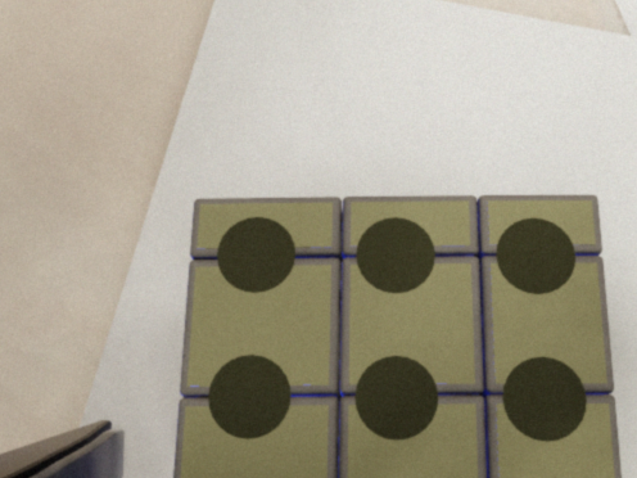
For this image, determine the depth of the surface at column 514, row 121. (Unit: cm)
The distance from the camera to the surface at column 514, row 121 is 16.9 cm.
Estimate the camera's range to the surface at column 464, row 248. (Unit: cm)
The estimated depth of the surface at column 464, row 248 from the camera is 10.2 cm.
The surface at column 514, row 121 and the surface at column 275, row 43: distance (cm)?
Measured in 3D, the distance from the surface at column 514, row 121 to the surface at column 275, row 43 is 5.9 cm.
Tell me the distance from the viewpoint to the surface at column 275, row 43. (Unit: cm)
From the viewpoint of this photo, the surface at column 275, row 43 is 17.9 cm away.
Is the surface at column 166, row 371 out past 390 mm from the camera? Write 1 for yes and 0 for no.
0
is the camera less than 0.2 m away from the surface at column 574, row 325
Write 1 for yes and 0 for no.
1
